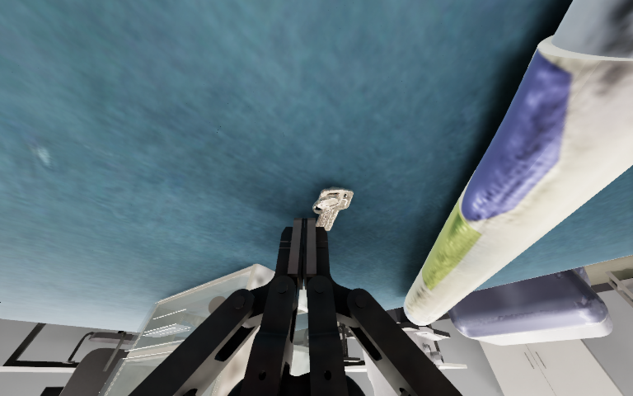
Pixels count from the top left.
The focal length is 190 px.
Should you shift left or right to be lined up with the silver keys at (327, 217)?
Right
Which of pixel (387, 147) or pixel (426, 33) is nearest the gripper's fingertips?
Pixel (387, 147)
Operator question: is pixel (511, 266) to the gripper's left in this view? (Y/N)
N
